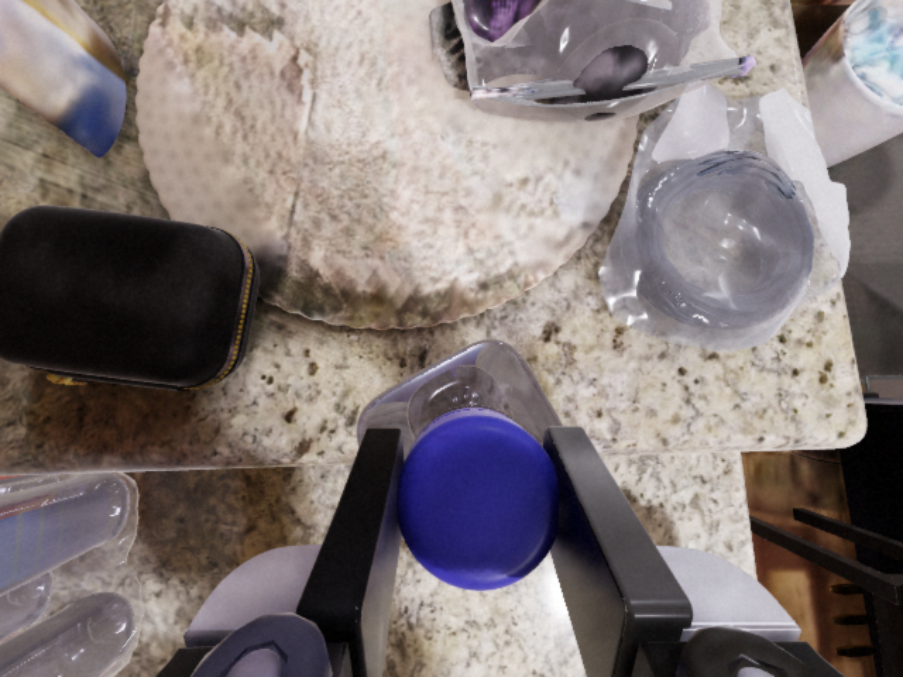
- up/down move to align with the black zip case near [146, 303] (tool frame): 0.8 cm up.
- Up or down in image to aim the gripper at the clear plastic packaging near [689, 260]: Up.
- L/R of the clear plastic packaging near [689, 260] w.r.t. gripper: Right.
- estimated depth of the black zip case near [146, 303]: 19.2 cm.
- gripper approach distance the clear plastic packaging near [689, 260]: 17.9 cm.
- L/R offset from the fingertips to the black zip case near [146, 303]: 17.0 cm left.
